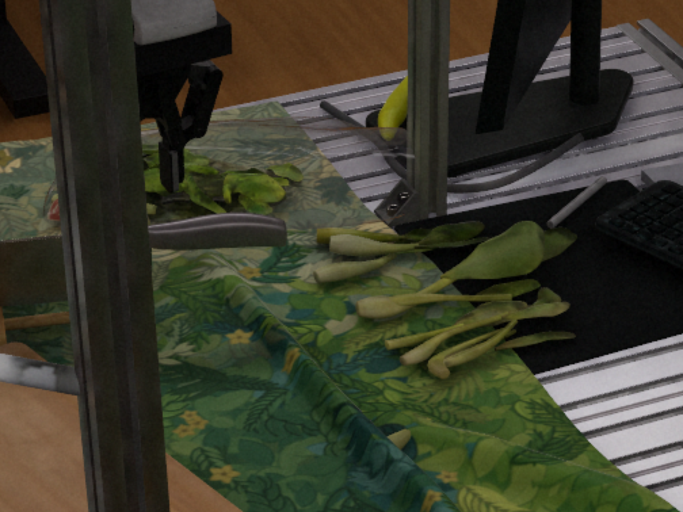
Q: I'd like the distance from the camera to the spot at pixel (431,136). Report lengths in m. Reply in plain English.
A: The camera sees the spot at pixel (431,136) at a depth of 2.22 meters.
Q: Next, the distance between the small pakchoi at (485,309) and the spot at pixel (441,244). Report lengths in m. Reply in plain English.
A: Going straight from the small pakchoi at (485,309) to the spot at pixel (441,244) covers 0.10 meters.
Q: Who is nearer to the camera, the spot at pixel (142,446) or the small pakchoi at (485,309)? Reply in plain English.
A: Of the spot at pixel (142,446) and the small pakchoi at (485,309), the camera is closer to the spot at pixel (142,446).
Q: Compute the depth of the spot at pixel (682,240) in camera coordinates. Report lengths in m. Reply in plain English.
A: In camera coordinates, the spot at pixel (682,240) has a depth of 2.16 meters.
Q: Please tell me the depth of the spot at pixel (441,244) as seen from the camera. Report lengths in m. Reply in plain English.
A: The distance between the lens and the spot at pixel (441,244) is 2.19 meters.
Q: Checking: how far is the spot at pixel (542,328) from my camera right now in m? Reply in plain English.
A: In this image, the depth of the spot at pixel (542,328) is roughly 2.10 meters.
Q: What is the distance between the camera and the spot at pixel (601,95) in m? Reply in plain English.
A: The z-distance from the camera to the spot at pixel (601,95) is 2.42 meters.
